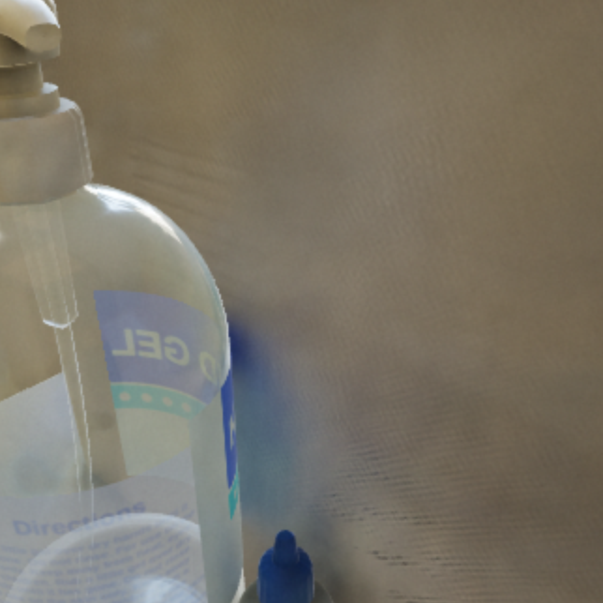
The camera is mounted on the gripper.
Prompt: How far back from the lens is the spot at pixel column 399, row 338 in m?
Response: 0.175

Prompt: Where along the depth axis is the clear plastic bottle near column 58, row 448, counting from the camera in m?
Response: 0.153

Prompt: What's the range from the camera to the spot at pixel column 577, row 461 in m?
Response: 0.154

